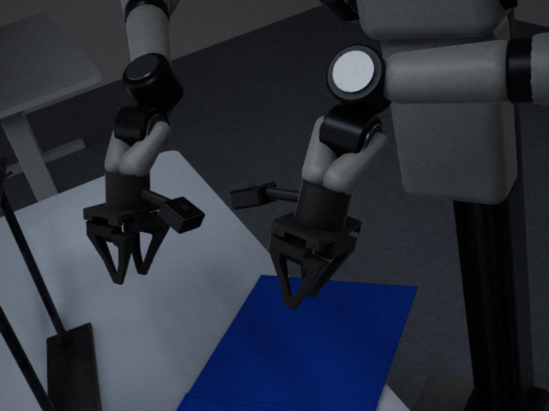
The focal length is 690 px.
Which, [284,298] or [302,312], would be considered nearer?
[284,298]

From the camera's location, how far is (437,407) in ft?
5.479

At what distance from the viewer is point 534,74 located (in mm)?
636

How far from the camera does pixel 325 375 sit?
3.456 ft

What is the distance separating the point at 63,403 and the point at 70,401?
11 mm

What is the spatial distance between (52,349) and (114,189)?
51.7cm

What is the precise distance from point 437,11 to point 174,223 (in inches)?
17.18

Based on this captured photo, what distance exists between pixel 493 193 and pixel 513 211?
0.675 ft

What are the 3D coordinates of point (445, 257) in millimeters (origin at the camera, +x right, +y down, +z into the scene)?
(613, 186, 2476)

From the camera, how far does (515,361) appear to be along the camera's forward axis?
1390mm

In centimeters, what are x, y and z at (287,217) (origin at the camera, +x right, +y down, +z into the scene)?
(1.5, 1.4, 75.6)

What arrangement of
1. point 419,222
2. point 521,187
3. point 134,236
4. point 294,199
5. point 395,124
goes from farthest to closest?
point 419,222
point 521,187
point 395,124
point 134,236
point 294,199

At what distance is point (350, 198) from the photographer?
0.746 metres

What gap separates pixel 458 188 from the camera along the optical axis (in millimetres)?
1072

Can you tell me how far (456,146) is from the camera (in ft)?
3.387

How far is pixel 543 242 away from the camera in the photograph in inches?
95.29

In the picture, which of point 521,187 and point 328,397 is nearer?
point 328,397
